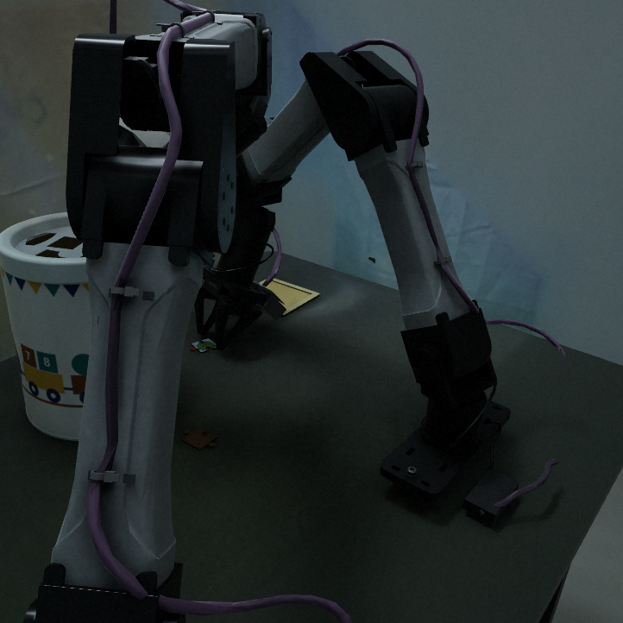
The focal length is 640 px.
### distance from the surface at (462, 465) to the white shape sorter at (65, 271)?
46.4 cm

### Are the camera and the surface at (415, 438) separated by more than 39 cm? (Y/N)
Y

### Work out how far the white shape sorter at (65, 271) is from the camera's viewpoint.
65.7 cm

